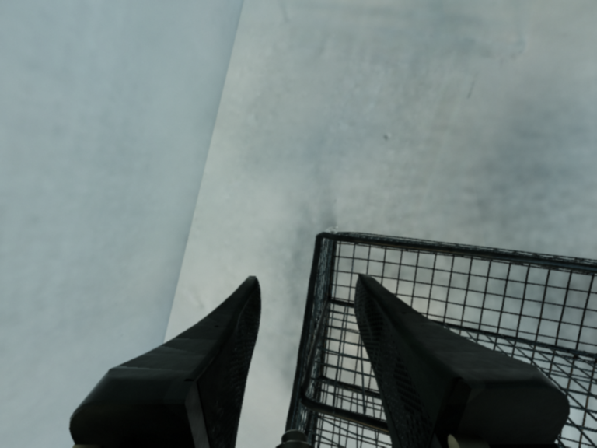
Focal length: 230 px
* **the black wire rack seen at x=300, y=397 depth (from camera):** 10.3cm
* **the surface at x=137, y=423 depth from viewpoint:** 4.5cm
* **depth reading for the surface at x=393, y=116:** 23.2cm
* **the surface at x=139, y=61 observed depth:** 17.8cm
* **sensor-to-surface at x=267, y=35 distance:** 25.8cm
